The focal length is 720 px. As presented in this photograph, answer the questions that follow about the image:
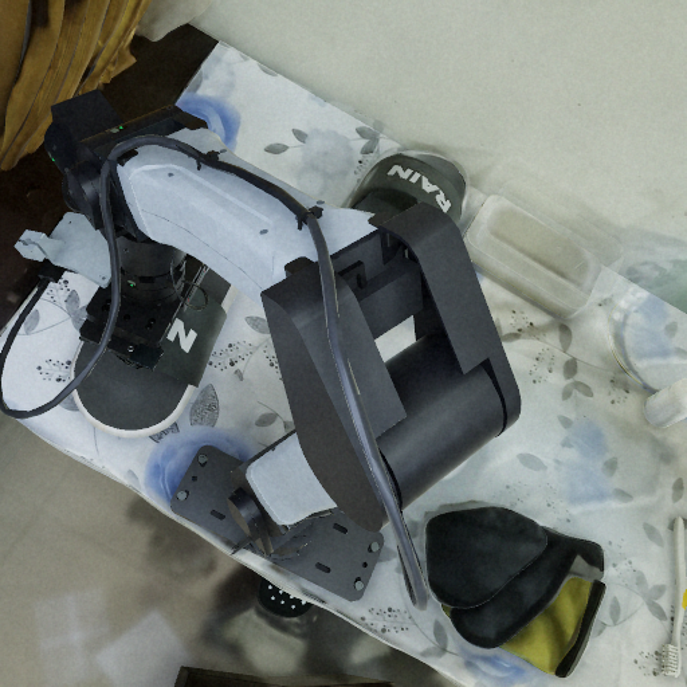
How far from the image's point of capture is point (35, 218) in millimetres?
765

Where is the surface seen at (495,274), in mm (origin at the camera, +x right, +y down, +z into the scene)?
(182, -83, 865)

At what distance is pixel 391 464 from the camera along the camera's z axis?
31.0 centimetres

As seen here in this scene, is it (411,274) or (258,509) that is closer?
(411,274)

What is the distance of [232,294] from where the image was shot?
2.480ft

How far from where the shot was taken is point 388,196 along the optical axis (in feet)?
2.786

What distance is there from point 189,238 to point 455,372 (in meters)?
0.169

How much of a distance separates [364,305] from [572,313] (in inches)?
23.32

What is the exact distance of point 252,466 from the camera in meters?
0.531

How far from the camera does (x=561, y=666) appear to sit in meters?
0.698

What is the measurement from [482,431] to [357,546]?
38.7cm

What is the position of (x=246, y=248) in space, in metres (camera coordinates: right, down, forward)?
(-0.046, -0.045, 0.343)

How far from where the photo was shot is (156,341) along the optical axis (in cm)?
58.6

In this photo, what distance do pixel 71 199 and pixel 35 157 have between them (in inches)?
14.06

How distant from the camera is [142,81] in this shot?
0.864 meters

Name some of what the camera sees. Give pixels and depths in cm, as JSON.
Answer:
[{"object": "clear plastic container", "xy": [536, 224], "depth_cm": 88.0}]

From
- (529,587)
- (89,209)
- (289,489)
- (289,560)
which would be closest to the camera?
(89,209)

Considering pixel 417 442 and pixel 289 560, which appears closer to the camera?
pixel 417 442
